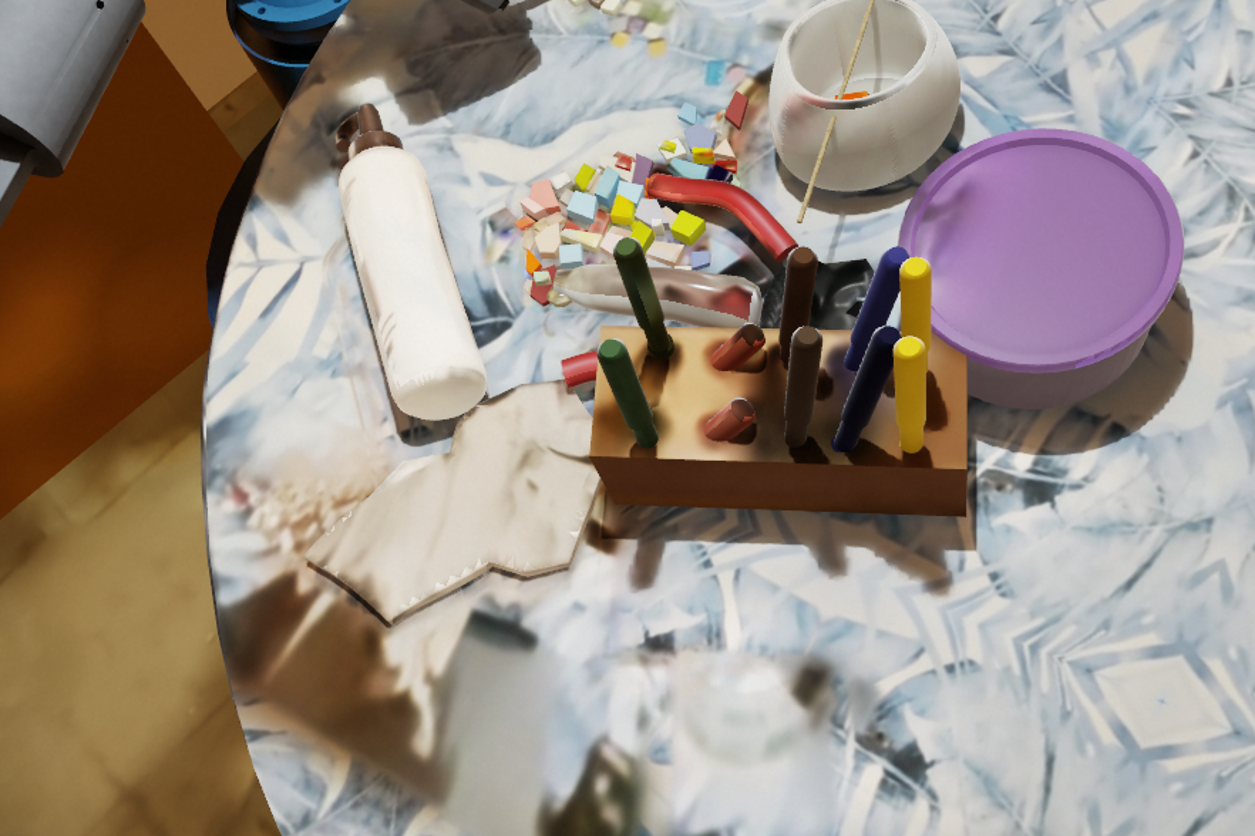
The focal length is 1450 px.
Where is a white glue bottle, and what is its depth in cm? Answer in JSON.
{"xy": [401, 242], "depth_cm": 88.4}
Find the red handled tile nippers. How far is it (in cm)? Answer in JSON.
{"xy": [733, 198], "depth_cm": 88.1}
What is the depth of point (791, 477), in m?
0.79
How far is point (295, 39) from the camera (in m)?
1.11
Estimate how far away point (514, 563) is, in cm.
84.0
